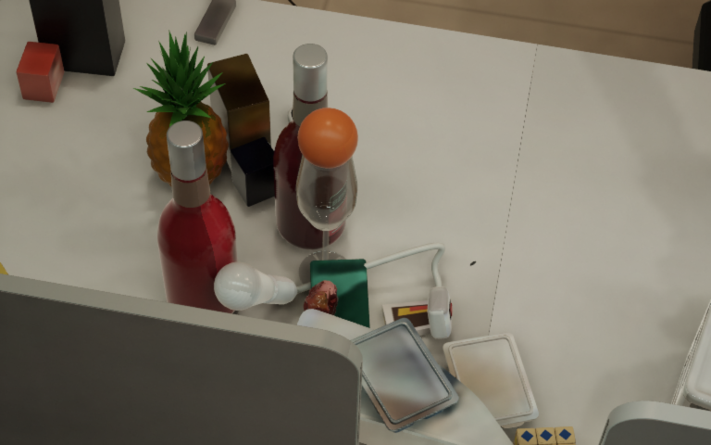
1. Figure out whether the orange or the small red box near (41, 82) is nearer the camera.
orange
2. How wide do my fingers need to spread to hold the orange, in meters? Leave out the unit.
0.06
3. Tell me the distance between the pineapple near (179, 100) and the orange near (322, 140). Use meters. Leave out the unit.
0.24
